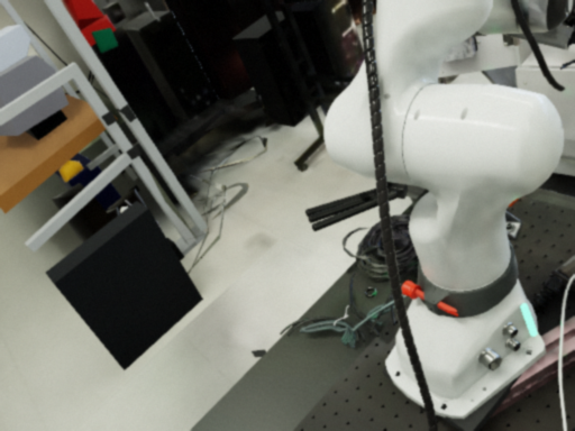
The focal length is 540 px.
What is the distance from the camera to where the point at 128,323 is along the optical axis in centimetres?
209.7

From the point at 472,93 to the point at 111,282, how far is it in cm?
175.2

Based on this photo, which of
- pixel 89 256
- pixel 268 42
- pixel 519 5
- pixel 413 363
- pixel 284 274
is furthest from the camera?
pixel 268 42

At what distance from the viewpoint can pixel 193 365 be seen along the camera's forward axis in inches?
79.73

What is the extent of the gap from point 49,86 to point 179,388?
1214mm

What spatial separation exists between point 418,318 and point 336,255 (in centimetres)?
146.9

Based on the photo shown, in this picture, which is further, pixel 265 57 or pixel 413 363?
pixel 265 57

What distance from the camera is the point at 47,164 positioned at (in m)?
2.123

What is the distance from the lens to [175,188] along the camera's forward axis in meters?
2.451

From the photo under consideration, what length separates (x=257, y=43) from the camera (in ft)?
9.106

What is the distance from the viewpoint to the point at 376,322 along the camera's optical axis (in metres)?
0.899

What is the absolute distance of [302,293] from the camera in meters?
2.086

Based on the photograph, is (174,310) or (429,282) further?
(174,310)

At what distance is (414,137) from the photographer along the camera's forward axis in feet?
1.717

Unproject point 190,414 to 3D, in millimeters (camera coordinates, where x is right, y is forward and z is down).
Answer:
(-337, 1859, 693)

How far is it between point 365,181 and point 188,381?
1166mm

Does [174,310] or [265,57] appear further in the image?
[265,57]

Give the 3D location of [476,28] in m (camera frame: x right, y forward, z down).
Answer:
(0.182, 0.515, -0.180)

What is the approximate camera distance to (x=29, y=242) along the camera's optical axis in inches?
82.79

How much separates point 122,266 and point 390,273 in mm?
1632

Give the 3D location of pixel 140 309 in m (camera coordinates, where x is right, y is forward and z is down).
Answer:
(-0.579, 2.112, 0.370)

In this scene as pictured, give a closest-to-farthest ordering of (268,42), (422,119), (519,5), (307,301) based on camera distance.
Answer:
(422,119), (519,5), (307,301), (268,42)

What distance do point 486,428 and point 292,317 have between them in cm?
133.9
